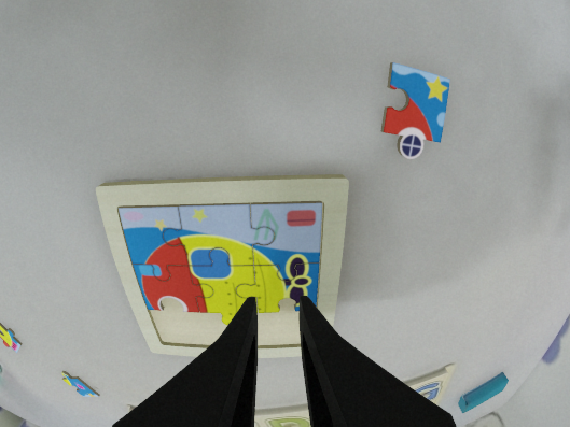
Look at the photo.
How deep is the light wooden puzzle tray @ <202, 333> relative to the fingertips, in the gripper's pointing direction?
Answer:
approximately 18 millimeters
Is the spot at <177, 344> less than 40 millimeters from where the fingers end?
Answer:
no
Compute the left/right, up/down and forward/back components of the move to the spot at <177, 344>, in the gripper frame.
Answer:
58 millimeters left, then 50 millimeters down, then 16 millimeters forward
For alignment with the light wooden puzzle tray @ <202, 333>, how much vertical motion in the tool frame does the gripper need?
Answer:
40 millimeters down
